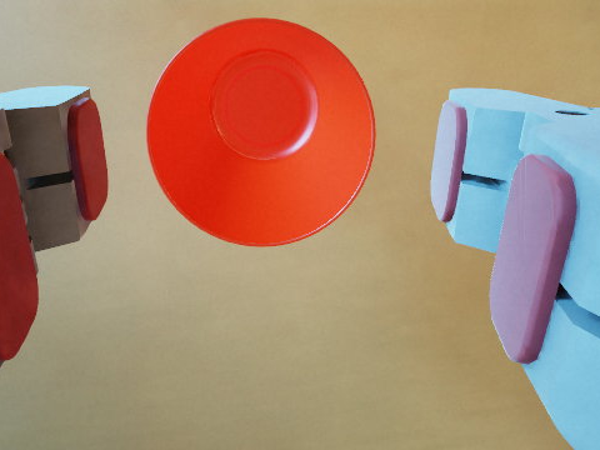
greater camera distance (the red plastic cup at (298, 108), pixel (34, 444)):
pixel (34, 444)
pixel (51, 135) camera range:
10.5cm
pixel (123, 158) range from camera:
24.2cm
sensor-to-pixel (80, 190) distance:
11.4cm
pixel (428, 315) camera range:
29.0cm
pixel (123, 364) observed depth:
29.1cm
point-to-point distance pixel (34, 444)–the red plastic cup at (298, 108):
28.8cm
